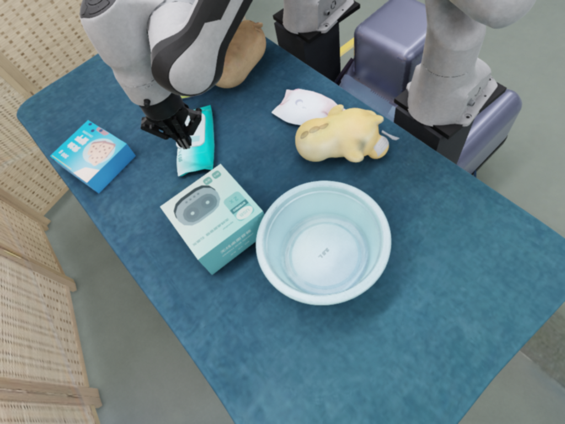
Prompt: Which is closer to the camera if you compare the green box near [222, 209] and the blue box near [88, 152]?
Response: The green box.

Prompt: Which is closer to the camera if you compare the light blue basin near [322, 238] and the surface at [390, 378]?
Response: The surface at [390, 378].

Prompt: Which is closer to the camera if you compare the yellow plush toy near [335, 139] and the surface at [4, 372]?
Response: The yellow plush toy near [335, 139].

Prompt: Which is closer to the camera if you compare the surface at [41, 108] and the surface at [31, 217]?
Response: The surface at [41, 108].

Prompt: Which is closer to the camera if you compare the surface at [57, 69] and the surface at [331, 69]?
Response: The surface at [331, 69].

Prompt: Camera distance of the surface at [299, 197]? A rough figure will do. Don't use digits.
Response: Eighty-four centimetres.

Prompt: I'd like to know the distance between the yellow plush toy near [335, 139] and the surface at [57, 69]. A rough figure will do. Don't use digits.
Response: One hundred thirty-one centimetres.

